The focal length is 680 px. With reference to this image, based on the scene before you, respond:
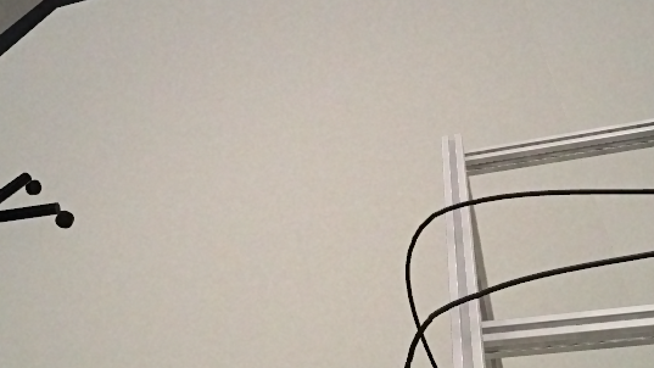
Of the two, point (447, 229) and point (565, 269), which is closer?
point (565, 269)

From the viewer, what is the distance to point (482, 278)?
765 mm

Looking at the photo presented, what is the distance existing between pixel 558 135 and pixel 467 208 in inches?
6.13

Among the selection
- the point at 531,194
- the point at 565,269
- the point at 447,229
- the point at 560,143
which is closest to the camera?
the point at 565,269

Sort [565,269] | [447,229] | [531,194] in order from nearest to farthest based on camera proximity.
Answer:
1. [565,269]
2. [531,194]
3. [447,229]

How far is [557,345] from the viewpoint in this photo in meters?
0.480

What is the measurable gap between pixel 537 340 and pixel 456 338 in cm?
6.1

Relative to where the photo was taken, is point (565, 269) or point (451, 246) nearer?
point (565, 269)

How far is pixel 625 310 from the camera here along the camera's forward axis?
0.473m

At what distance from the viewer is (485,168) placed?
683mm

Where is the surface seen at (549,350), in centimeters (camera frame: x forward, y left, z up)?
(48.1, -15.9, -11.8)

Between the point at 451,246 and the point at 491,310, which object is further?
the point at 491,310

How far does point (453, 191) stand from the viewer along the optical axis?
0.618 m

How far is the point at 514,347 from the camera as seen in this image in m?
0.490

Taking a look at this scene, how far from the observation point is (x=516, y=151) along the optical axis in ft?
2.193

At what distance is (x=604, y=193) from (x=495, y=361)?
0.401 m

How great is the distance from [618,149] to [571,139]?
43mm

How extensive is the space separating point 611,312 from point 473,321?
0.097 m

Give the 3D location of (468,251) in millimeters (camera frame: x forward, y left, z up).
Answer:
(536, -113, -54)

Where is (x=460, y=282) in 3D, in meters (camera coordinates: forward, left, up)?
(0.519, -0.104, -0.075)

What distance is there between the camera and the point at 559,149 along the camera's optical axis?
661 millimetres

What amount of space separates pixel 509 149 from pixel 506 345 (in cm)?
25.0

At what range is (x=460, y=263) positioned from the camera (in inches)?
21.11
